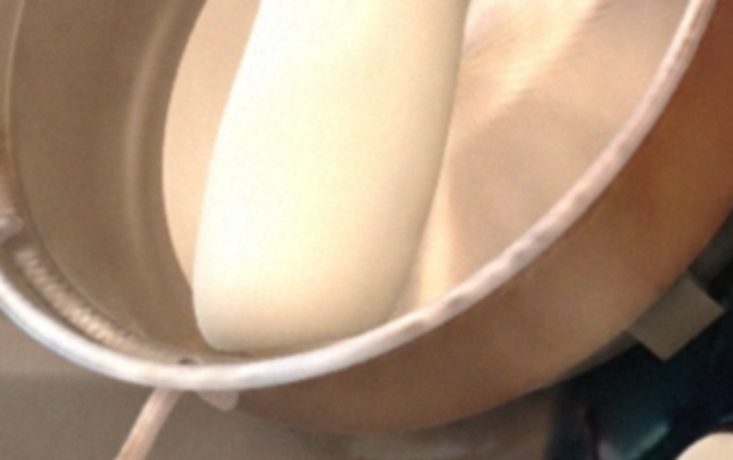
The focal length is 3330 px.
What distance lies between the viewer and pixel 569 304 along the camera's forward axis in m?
0.339

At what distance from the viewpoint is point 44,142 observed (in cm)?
38.1

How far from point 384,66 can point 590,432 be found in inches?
1.86

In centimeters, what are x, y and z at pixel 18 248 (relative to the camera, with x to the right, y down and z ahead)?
(-3.8, 0.2, 36.5)

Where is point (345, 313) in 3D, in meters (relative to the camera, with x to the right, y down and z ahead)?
(-0.002, 0.009, 0.349)

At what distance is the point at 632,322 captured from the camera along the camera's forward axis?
0.347 metres

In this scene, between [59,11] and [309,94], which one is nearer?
[309,94]

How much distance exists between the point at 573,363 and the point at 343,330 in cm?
2.4

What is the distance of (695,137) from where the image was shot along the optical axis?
336mm

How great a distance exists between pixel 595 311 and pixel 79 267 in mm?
63

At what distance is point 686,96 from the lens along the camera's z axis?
0.334m

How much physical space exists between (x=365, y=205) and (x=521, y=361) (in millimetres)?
23

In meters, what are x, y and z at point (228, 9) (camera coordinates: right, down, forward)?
(-0.016, -0.026, 0.397)

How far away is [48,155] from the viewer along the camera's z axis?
0.381 meters

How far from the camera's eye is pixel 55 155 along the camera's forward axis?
15.05 inches

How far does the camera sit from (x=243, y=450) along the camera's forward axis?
0.385m

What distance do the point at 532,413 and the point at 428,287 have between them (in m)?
0.018

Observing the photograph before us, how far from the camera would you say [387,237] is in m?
0.350

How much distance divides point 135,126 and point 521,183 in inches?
2.16
